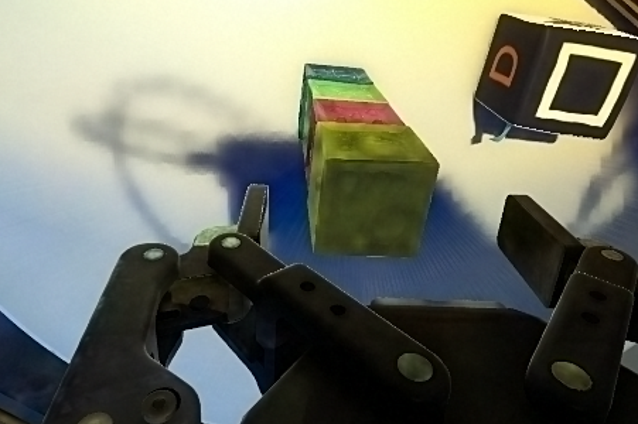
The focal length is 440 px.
> how far from the green block near (362, 95) are the gripper tips right now
Options: 161 millimeters | 75 millimeters | 34 millimeters
161 millimeters
> How far from the tips of my gripper is the blue block near (341, 74)?
Options: 387 millimeters | 226 millimeters
226 millimeters
> Find: distance between gripper tips and the yellow-green block near (379, 191).
Options: 8 millimeters | 38 millimeters | 18 millimeters
38 millimeters
